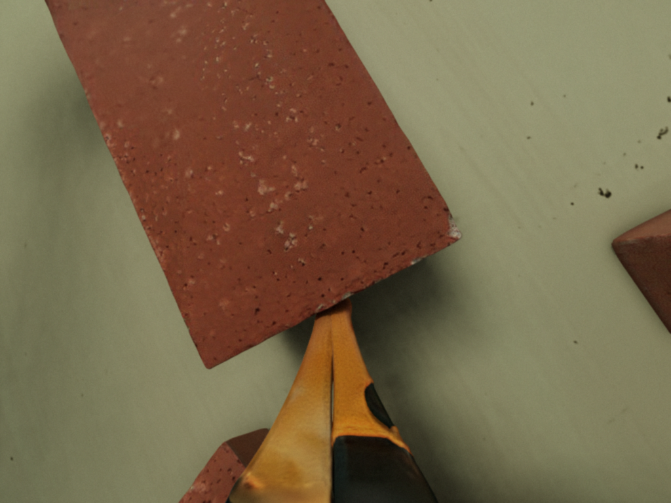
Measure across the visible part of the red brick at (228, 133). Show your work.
True size ≈ 11.9 cm
Edge pixels: (124, 186), (364, 66)
Size in the image = sqrt((364 - 124)^2 + (186 - 66)^2) = 268 px
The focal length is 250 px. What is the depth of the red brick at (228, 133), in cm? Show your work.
Distance = focal length * true size / size in the image = 250 * 11.9 / 268 = 11.1 cm
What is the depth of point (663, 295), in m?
0.13
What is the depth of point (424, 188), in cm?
9.9
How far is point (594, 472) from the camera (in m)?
0.14
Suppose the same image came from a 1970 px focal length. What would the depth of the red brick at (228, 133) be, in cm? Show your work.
Distance = focal length * true size / size in the image = 1970 * 11.9 / 268 = 87.5 cm
